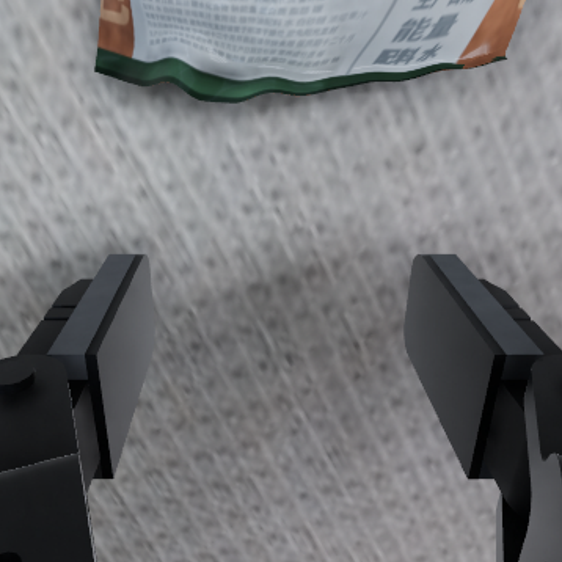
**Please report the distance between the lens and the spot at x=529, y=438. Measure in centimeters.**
Maybe 6.4 centimetres.

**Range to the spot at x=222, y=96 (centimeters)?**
11.3 centimetres from the camera.

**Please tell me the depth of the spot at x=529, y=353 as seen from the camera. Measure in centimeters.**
I'd estimate 7.6 centimetres.

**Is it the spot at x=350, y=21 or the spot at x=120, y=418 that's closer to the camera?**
That's the spot at x=120, y=418.

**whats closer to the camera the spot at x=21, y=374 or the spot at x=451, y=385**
The nearer one is the spot at x=21, y=374.

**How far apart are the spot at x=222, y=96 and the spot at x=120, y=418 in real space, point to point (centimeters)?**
They're about 6.7 centimetres apart.

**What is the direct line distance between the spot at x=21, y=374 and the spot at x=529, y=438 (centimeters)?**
Close to 5.9 centimetres.

